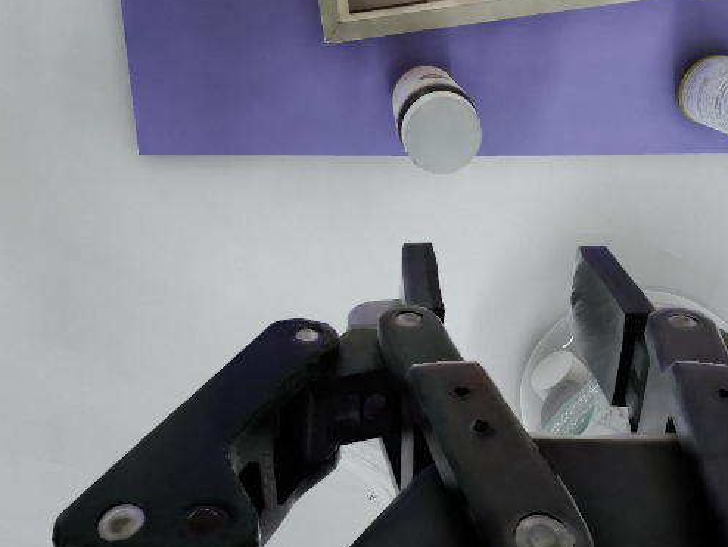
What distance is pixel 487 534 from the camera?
7.5cm

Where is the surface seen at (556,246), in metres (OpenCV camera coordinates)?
(0.079, -0.011, 0.285)

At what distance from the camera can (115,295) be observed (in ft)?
0.970

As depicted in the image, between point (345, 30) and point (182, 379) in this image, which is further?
point (182, 379)

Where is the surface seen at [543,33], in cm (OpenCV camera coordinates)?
(6.5, -8.7, 25.2)

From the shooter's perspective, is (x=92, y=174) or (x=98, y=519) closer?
(x=98, y=519)

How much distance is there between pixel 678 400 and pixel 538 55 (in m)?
0.185

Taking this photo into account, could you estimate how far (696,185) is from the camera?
275 mm

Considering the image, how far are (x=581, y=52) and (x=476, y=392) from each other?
0.641ft

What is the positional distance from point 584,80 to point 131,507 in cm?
22.9

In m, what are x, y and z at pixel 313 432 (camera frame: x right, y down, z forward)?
(-0.009, 0.028, 0.122)

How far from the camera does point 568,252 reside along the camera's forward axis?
286 millimetres

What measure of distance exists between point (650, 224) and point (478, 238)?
69 mm

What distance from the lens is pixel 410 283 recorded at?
0.485ft

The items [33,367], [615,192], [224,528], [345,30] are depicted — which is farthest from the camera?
[33,367]

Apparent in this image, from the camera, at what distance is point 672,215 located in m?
0.279

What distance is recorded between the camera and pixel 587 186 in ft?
0.903

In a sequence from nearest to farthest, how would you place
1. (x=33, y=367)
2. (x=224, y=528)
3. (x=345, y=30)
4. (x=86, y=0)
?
(x=224, y=528)
(x=345, y=30)
(x=86, y=0)
(x=33, y=367)

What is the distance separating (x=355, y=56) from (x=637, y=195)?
123 mm

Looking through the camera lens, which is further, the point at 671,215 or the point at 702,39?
the point at 671,215

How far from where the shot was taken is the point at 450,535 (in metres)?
0.082

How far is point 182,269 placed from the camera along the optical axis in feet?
0.954

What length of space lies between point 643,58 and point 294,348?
0.201 meters
